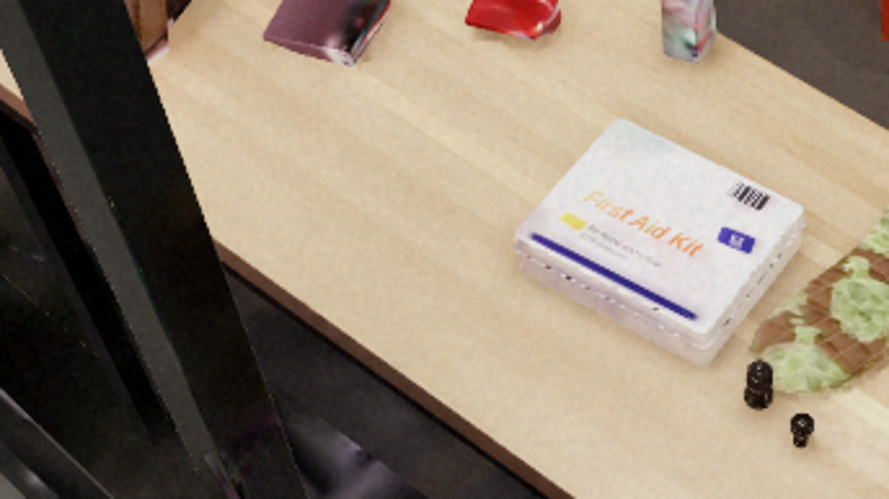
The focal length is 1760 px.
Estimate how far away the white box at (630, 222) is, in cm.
191.9
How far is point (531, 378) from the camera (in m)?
1.837
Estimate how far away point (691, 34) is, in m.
2.016
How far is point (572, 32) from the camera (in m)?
2.098
